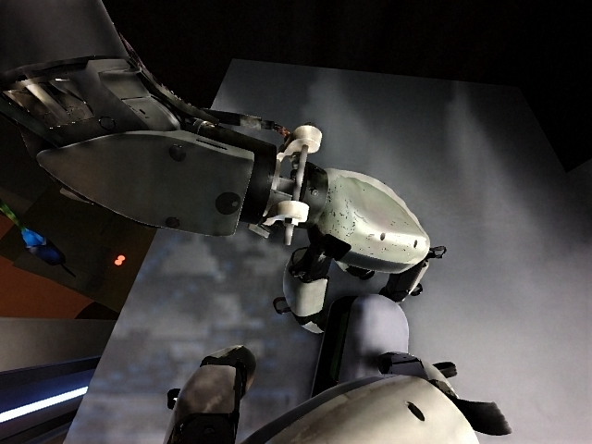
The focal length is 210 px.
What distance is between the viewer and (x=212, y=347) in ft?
0.738

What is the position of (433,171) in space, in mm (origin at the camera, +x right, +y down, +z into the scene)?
(216, -79, 337)

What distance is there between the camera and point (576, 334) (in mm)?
240

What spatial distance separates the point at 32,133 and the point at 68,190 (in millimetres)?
28

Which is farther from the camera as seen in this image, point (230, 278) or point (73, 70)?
point (230, 278)

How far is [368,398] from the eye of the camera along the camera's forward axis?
68 mm

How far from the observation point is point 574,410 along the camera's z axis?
0.210m

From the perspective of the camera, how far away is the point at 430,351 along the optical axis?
0.750 feet

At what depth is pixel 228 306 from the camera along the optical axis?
0.796 ft

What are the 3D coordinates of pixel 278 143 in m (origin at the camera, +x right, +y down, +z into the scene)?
(-0.028, -0.129, 0.353)

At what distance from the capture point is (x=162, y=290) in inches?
9.76

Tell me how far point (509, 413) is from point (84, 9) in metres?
0.416

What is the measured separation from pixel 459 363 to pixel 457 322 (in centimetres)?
4.0

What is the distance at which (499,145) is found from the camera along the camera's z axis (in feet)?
1.199

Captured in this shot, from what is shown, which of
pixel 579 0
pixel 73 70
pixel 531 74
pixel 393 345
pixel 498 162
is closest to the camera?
pixel 73 70

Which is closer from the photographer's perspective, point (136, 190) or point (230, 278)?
point (136, 190)

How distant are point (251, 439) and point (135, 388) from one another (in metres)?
0.225

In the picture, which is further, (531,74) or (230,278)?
(531,74)

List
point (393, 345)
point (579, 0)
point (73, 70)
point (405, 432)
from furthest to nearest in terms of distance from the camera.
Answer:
point (579, 0)
point (393, 345)
point (73, 70)
point (405, 432)

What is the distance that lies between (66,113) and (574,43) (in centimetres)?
101.4

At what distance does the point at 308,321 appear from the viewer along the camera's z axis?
0.189 metres

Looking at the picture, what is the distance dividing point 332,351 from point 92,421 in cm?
23.1

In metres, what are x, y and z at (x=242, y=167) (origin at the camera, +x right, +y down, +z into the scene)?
(-0.026, -0.027, 0.105)
